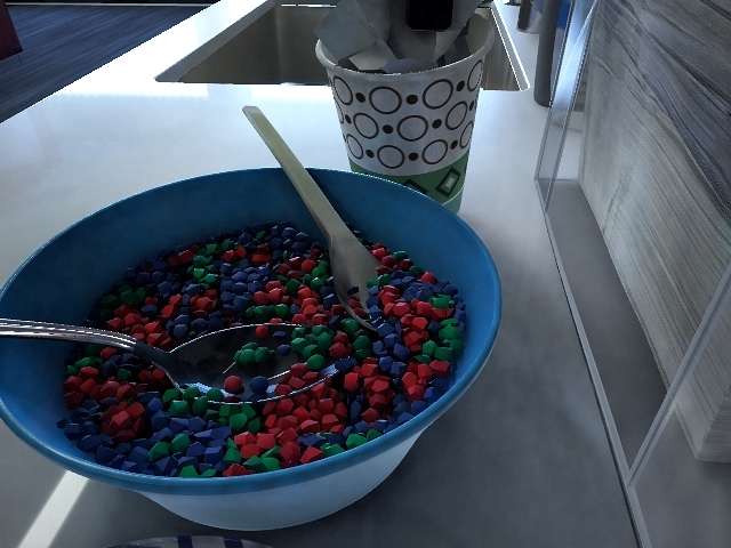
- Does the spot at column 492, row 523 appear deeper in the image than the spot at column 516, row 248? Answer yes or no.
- no
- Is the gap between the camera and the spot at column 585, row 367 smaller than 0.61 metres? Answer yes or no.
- yes
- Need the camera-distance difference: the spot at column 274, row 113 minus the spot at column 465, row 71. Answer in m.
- ~0.265 metres
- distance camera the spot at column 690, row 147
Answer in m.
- ~0.191 metres
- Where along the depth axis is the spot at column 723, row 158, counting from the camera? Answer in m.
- ~0.166 metres
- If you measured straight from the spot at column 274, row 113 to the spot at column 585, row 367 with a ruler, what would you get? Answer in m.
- ~0.381 metres
